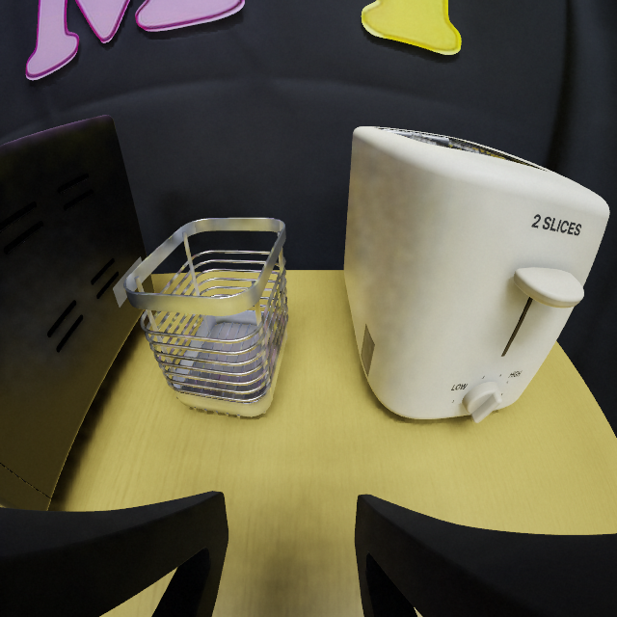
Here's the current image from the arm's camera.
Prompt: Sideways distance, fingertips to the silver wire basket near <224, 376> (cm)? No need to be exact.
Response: 6 cm to the left.

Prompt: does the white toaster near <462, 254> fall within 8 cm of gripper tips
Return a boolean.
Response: False

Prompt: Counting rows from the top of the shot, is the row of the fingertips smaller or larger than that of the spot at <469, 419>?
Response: Larger.

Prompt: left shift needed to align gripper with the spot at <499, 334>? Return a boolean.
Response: False

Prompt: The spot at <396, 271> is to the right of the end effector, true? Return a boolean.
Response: True

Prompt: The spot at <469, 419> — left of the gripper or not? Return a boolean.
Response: False

